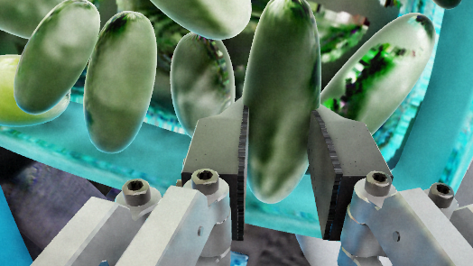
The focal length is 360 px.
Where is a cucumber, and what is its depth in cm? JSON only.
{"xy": [292, 98], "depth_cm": 10.4}
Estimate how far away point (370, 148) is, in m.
0.084
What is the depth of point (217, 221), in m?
0.067
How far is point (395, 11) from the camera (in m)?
0.160
